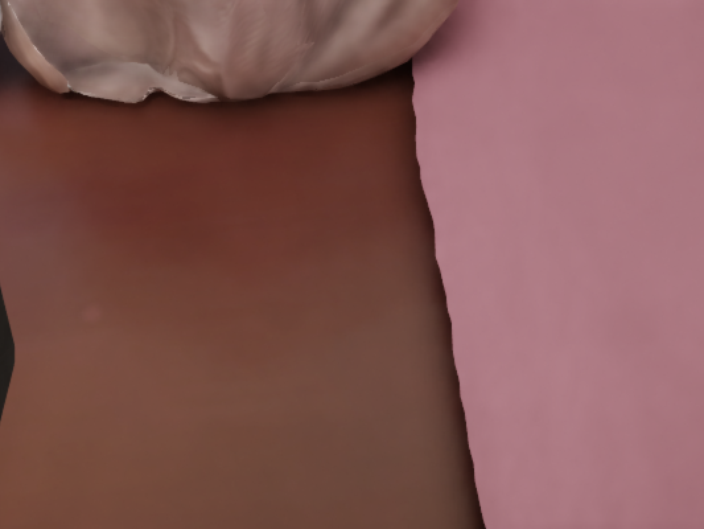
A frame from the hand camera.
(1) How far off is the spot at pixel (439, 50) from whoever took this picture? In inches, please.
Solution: about 10.4in
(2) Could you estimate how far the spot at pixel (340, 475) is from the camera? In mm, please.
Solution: about 185mm
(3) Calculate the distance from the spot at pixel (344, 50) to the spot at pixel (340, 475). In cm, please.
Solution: about 11.7cm
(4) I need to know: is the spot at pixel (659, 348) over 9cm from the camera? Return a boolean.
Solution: true
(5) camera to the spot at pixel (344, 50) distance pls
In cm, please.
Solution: about 25.4cm
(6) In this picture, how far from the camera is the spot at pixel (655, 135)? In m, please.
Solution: about 0.236m
